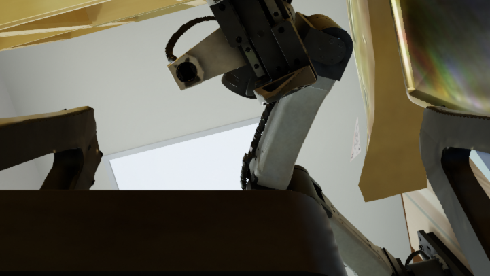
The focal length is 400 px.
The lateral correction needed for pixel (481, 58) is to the right.
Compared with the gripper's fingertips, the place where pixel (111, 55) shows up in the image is higher.
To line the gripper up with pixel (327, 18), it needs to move 0.12 meters to the right.
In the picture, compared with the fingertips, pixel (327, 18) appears higher.
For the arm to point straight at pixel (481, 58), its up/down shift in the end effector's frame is 0.04 meters down.
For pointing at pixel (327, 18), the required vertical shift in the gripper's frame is down.
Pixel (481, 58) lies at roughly 0.30 meters from the camera.
